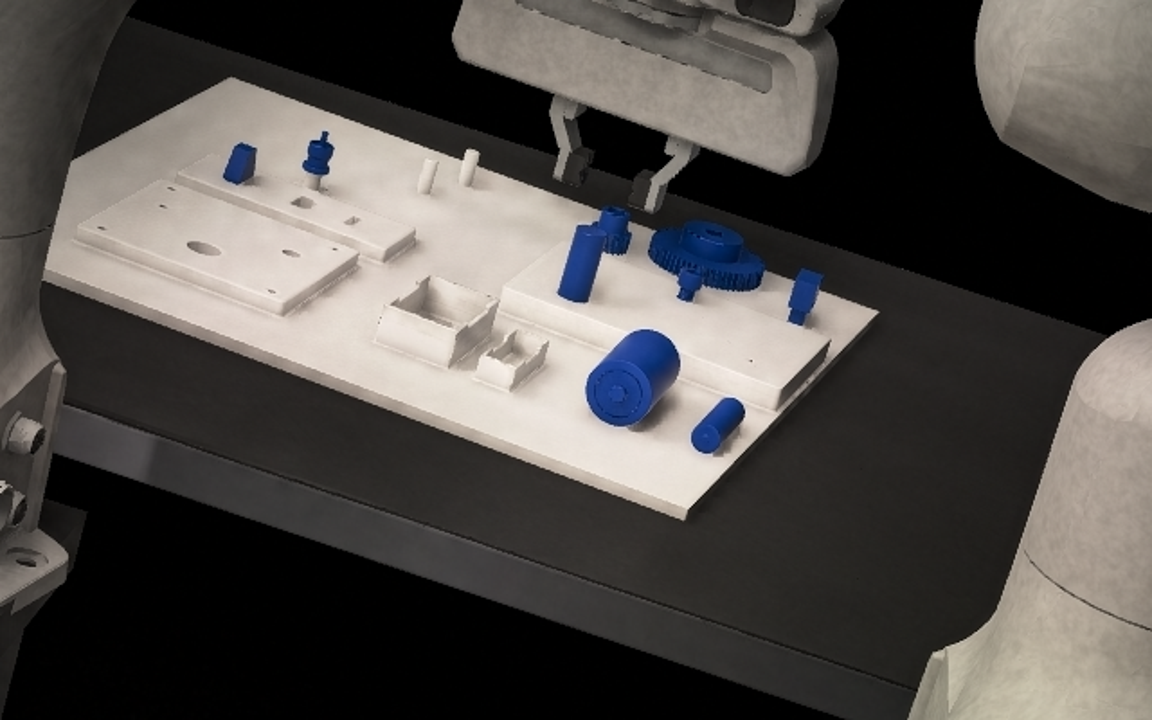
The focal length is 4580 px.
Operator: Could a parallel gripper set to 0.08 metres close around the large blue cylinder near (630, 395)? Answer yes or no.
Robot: yes
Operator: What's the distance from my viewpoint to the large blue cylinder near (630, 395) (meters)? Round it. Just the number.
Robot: 2.2
